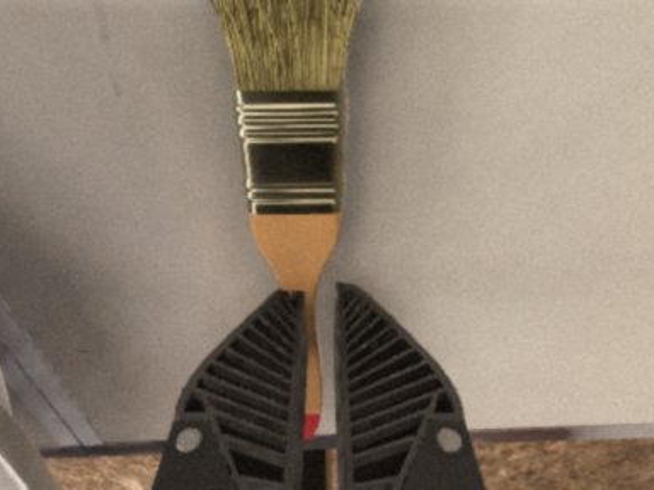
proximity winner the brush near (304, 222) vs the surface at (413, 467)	The surface at (413, 467).
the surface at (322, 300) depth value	136 mm.
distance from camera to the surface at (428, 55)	93 mm.
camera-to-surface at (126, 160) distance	107 mm.
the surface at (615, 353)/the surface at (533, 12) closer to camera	The surface at (533, 12).
